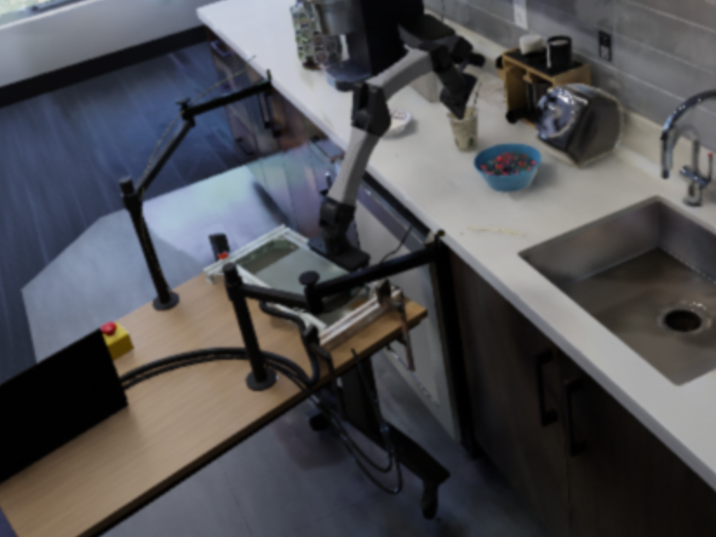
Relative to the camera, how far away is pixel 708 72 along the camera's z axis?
2143 millimetres

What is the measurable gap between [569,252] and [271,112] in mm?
1675

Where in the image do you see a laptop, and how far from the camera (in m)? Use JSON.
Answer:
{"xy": [73, 400], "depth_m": 2.056}

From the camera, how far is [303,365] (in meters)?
2.199

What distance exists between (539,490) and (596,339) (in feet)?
2.290

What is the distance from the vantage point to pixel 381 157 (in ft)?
8.864

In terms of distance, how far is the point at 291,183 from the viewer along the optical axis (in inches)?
146.85

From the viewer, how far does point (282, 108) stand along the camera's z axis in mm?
3427

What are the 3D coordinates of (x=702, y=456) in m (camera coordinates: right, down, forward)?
(0.586, 0.316, 1.644)

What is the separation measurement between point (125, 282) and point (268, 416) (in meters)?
2.065

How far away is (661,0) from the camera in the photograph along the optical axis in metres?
2.188

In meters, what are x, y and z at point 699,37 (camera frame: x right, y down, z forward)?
(0.777, -0.535, 2.122)

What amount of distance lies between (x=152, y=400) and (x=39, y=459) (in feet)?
0.927

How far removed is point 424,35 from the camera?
9.339ft

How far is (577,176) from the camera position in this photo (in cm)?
243.9
